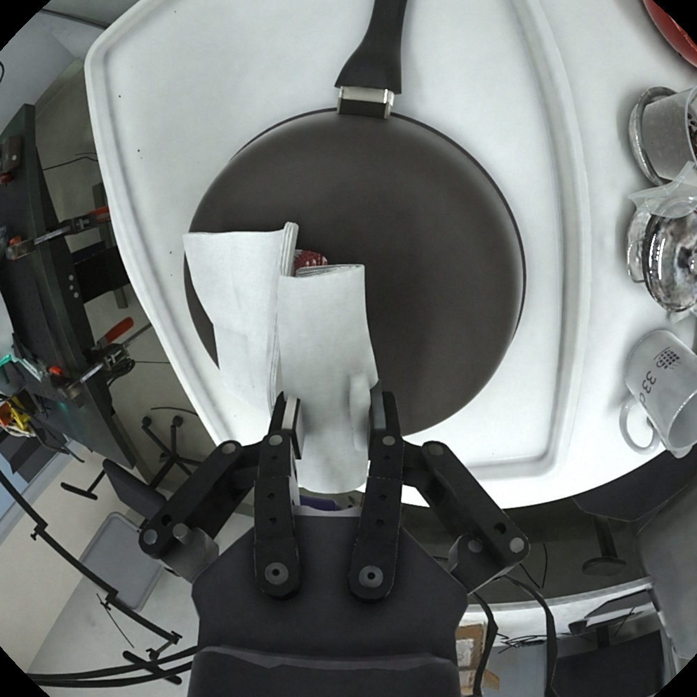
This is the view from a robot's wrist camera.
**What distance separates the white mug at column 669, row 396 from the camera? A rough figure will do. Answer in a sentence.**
Looking through the camera, the white mug at column 669, row 396 is about 0.17 meters away.

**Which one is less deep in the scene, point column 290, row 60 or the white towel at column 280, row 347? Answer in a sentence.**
Between point column 290, row 60 and the white towel at column 280, row 347, the one that comes first in depth is the white towel at column 280, row 347.

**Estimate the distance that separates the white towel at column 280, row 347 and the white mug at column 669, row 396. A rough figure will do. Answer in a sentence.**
The actual distance between the white towel at column 280, row 347 and the white mug at column 669, row 396 is close to 0.31 meters.

